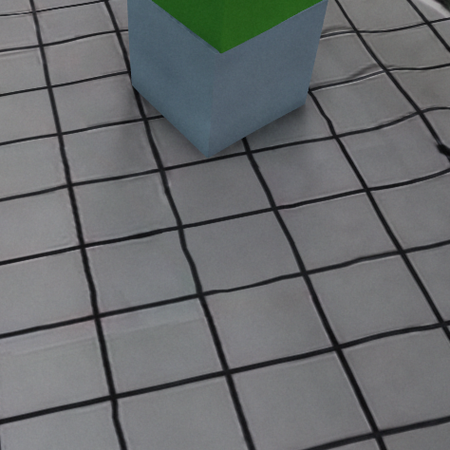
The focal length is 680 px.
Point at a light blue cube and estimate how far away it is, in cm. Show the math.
Pixel: (192, 101)
Edges: (130, 66), (310, 81)
Size in pixels = √((310 − 130)² + (81 − 66)²) = 181 px
Real size ≈ 9.8 cm
Depth = focal length × real size / size in pixels = 680 × 9.8 / 181 = 36.8 cm
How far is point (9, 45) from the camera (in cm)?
41.8
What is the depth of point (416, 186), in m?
0.34
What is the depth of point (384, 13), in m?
0.43
